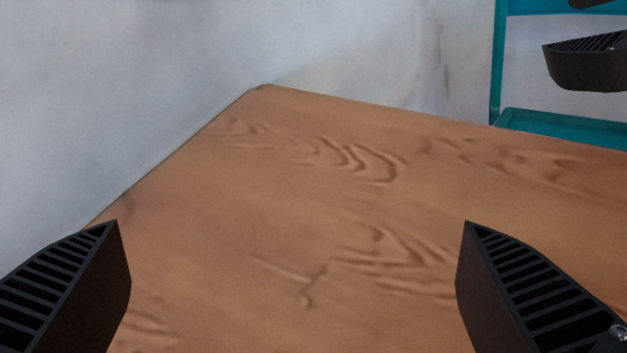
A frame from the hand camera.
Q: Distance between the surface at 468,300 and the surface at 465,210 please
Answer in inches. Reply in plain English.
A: As the crow flies, the surface at 468,300 to the surface at 465,210 is 12.5 in.
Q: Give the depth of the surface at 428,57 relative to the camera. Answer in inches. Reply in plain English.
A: In camera coordinates, the surface at 428,57 has a depth of 43.3 in.
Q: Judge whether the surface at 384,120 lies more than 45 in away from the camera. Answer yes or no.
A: No.
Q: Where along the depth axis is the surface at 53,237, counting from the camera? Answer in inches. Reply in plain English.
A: The z-distance from the camera to the surface at 53,237 is 21.2 in.
